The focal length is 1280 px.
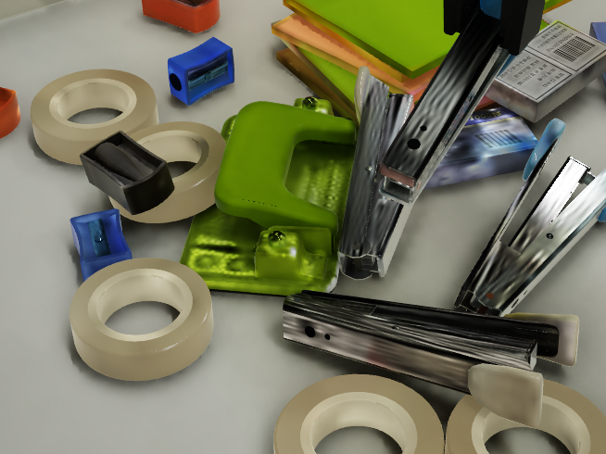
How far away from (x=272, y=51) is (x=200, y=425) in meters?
0.212

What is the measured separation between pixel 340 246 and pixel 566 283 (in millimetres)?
80

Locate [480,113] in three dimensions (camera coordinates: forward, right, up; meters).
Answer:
(0.503, 0.070, 0.045)

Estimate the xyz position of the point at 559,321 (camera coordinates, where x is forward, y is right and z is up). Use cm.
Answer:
(40.1, 8.0, -2.9)

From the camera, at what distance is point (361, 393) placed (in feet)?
1.284

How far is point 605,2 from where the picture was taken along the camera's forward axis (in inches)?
23.01

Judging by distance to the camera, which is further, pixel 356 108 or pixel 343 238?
pixel 356 108

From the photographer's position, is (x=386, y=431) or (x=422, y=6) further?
(x=422, y=6)

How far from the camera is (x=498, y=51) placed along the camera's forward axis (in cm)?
41.5

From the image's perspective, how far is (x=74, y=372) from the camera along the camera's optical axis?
1.372 feet

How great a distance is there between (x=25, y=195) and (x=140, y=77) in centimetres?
8.6

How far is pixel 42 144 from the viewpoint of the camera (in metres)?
0.504

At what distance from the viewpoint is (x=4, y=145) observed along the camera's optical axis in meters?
0.513

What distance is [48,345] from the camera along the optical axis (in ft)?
1.404

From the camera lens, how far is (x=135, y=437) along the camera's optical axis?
39.7 centimetres

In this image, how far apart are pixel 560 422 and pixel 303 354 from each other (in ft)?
0.285

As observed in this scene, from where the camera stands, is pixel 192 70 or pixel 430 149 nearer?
pixel 430 149

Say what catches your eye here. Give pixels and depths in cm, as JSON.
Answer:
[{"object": "stapler", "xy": [430, 121], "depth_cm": 39.5}, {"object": "black sharpener", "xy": [112, 170], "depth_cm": 46.1}, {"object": "tape roll", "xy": [379, 407], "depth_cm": 38.9}]
